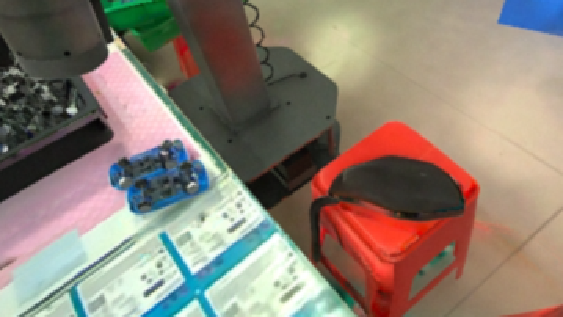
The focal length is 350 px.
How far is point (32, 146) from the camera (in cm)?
56.3
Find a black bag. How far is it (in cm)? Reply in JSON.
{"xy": [386, 195], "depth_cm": 73.3}
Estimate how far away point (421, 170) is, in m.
0.760
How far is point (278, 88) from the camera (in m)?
1.153
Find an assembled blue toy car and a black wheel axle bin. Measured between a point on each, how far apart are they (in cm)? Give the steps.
Assembled blue toy car: pixel (190, 174), depth ≈ 57.6 cm
Black wheel axle bin: pixel (57, 142), depth ≈ 59.9 cm
Difference in the image plane ≈ 24.0 cm
Depth difference = 59.9 - 57.6 = 2.3 cm
Distance = sqrt(difference in the image plane^2 + depth difference^2) = sqrt(24.0^2 + 2.3^2) = 24.1 cm
